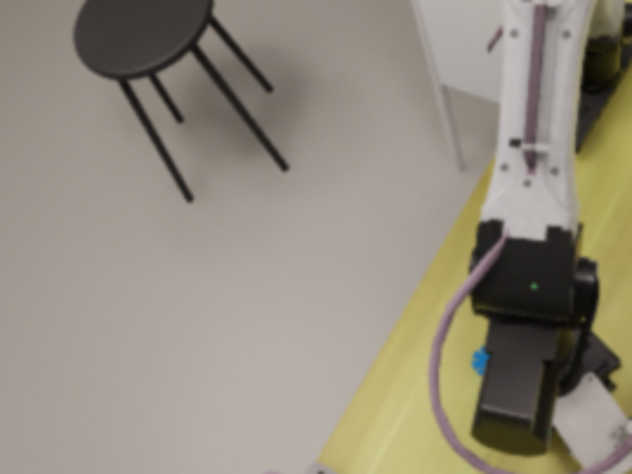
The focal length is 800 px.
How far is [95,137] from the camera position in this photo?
214.3 centimetres

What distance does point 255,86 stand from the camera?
81.19 inches

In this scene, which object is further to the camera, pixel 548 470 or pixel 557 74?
pixel 548 470

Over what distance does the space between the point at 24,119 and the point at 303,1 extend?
84.0cm

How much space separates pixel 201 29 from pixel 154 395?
782 millimetres

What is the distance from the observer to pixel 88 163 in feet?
6.92

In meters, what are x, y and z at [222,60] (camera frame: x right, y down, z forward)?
(-0.246, -0.469, 2.136)

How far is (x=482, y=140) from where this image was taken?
5.887ft

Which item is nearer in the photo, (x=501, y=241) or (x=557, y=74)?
(x=557, y=74)

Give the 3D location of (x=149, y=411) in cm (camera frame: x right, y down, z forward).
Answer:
(-36.0, 37.9, 173.1)

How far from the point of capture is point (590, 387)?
25.64 inches

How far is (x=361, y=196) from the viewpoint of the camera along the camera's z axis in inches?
71.64

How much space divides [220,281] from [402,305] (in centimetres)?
43.1

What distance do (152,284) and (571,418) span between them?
1372 millimetres

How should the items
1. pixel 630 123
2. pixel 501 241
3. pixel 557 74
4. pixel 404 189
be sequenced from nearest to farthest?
pixel 557 74 → pixel 501 241 → pixel 630 123 → pixel 404 189

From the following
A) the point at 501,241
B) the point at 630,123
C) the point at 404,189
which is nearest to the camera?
the point at 501,241

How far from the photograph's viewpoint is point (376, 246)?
5.747 ft

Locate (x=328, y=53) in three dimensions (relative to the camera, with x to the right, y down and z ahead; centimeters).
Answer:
(3.4, -46.8, 204.1)

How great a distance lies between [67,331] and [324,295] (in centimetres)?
63.0

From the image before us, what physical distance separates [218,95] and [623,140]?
4.527 ft

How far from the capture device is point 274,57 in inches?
82.17

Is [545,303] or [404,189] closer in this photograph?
[545,303]

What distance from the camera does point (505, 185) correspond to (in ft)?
1.73
